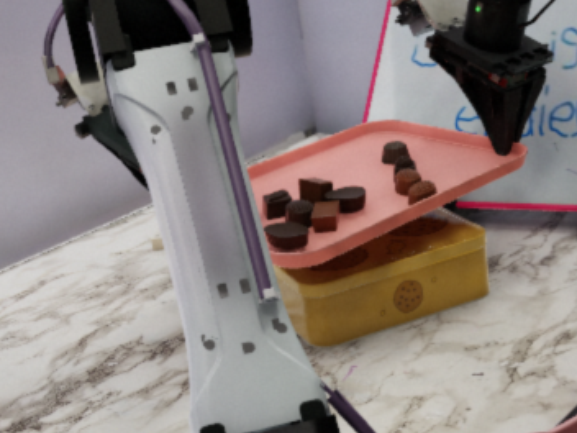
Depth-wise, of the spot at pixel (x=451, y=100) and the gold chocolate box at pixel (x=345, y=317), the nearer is the gold chocolate box at pixel (x=345, y=317).
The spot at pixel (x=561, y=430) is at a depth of seventy-one centimetres.
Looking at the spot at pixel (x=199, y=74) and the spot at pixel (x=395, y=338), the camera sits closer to the spot at pixel (x=199, y=74).
